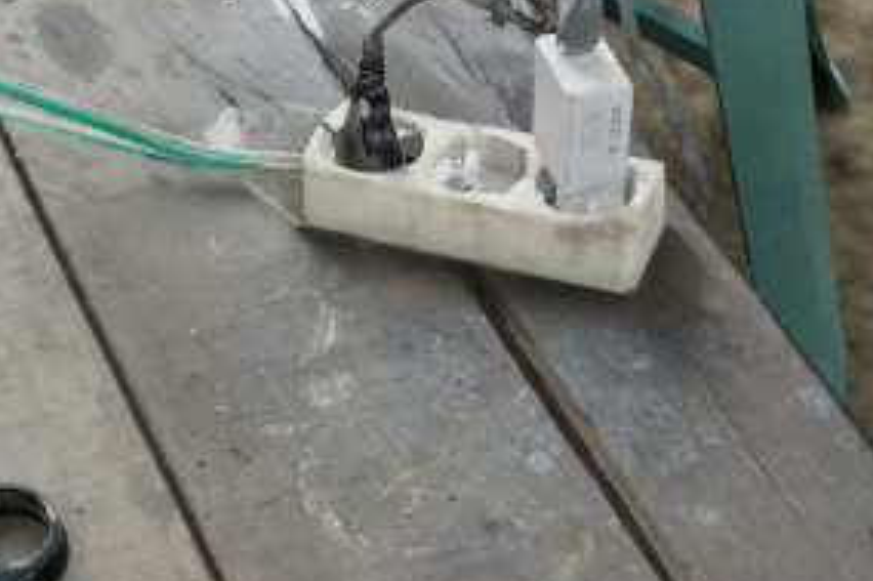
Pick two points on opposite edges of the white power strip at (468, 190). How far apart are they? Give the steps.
Real span ≈ 13.6 cm
Edges: (304, 158), (660, 229)
Apparent span = √((660 - 304)² + (229 - 158)²) = 363 px
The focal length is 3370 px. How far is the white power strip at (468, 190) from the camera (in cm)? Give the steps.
Distance from the camera = focal length × real span / apparent span = 3370 × 13.6 / 363 = 126.3 cm
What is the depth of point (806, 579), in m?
1.117
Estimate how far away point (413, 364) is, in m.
1.224
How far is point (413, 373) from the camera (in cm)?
122.0
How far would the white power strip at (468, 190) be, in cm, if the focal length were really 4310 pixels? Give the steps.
Distance from the camera = focal length × real span / apparent span = 4310 × 13.6 / 363 = 161.5 cm
